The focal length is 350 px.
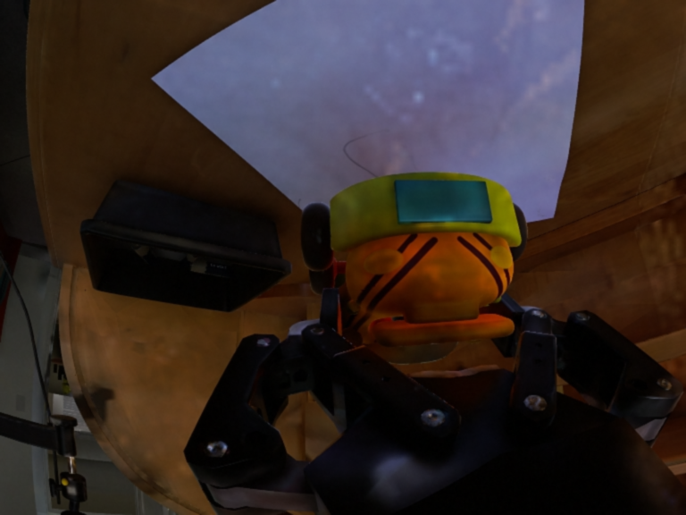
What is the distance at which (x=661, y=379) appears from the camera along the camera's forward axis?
69 mm

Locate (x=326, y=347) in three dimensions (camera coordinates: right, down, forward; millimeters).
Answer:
(-5, 28, 107)

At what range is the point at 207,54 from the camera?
141 millimetres

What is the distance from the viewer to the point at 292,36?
5.39 inches

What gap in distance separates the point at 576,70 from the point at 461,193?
5.05 inches

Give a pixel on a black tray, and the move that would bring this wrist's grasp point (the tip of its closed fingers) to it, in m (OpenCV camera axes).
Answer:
(156,219), offset (-0.170, -0.048, 0.061)

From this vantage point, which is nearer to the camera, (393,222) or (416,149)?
(393,222)

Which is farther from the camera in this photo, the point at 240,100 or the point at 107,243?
the point at 107,243

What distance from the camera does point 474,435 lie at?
2.74 inches

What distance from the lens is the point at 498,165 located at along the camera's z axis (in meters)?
0.232

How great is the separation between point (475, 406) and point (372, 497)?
1.46 inches

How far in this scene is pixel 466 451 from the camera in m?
0.066

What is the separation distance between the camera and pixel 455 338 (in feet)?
0.339

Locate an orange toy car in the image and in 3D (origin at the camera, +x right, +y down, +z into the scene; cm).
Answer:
(471,240), at (4.2, -0.5, 10.9)

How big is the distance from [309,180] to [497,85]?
0.143 meters

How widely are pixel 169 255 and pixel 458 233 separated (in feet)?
1.113

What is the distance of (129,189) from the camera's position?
0.228 metres

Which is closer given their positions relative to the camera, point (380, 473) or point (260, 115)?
point (380, 473)

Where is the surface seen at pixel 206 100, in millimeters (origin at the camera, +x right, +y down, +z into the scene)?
(-75, -86, 169)
